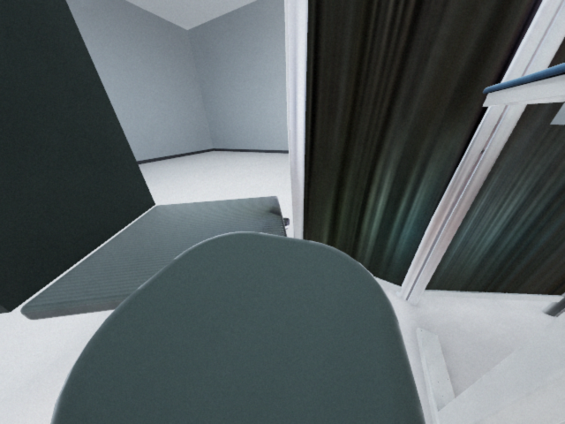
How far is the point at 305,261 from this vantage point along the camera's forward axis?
0.106 meters

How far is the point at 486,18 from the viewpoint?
35.0 cm

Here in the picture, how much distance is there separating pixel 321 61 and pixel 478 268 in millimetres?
887

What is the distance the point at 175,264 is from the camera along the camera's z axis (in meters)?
0.108

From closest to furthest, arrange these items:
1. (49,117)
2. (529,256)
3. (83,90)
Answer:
(49,117) → (83,90) → (529,256)

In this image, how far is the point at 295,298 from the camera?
0.084 m

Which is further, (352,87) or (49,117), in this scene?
(352,87)

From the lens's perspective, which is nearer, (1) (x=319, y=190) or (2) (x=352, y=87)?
(2) (x=352, y=87)

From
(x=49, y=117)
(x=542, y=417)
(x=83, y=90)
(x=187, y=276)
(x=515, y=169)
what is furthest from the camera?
(x=515, y=169)

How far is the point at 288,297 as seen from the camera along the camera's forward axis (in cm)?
8.4

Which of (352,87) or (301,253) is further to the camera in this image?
(352,87)

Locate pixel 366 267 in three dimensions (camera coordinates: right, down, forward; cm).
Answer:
(38.5, 25.2, 75.0)

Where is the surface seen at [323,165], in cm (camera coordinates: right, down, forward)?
(16.0, -18.1, 64.1)

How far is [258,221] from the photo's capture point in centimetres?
46.8

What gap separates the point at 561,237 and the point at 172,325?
1.004 m

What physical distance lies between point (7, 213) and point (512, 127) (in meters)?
1.004

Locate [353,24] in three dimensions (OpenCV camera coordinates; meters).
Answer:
(0.191, -0.505, 0.442)

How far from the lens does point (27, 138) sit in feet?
0.947

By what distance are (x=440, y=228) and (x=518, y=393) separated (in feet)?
1.317

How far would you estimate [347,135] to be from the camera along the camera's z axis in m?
0.560

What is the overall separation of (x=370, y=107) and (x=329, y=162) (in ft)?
0.663

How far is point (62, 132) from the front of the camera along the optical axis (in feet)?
1.113

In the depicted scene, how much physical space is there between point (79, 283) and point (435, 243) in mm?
943
